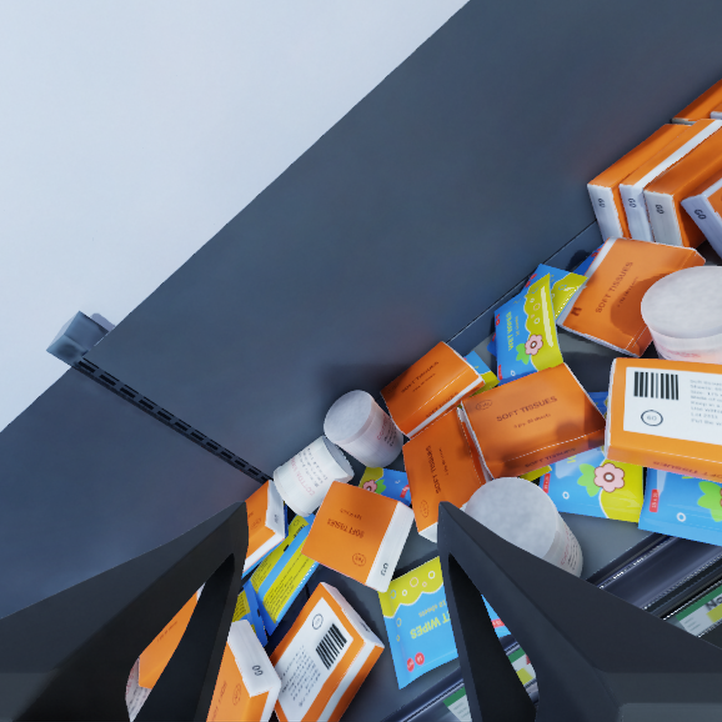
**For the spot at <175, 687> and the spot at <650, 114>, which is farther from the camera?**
The spot at <650, 114>

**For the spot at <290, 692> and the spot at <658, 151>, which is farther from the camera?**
The spot at <658, 151>

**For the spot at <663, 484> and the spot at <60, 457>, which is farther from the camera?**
The spot at <60, 457>

